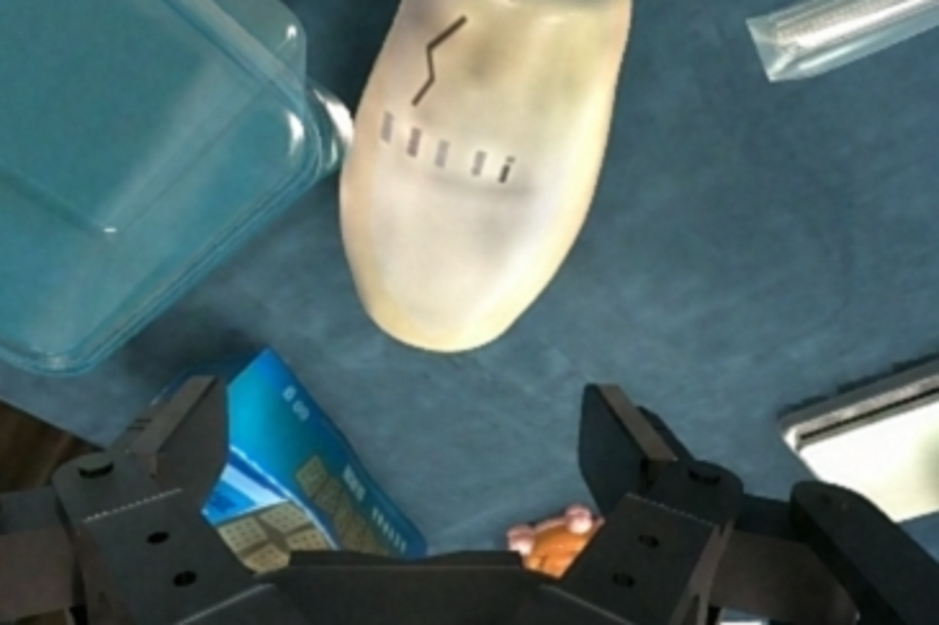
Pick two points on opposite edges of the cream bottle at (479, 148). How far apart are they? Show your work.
Physical span: about 6.6 cm
Opposite edges: (357, 112), (596, 184)
Span in the image = sqrt((596 - 357)^2 + (184 - 112)^2) = 250 px
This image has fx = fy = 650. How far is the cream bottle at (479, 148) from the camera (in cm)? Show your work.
Depth = focal length * physical span / span in the image = 650 * 6.6 / 250 = 17.2 cm
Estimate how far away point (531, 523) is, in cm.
37.8
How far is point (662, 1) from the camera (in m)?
0.175
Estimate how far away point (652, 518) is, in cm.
8.5
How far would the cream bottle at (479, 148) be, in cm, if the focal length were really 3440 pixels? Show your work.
Depth = focal length * physical span / span in the image = 3440 * 6.6 / 250 = 90.8 cm
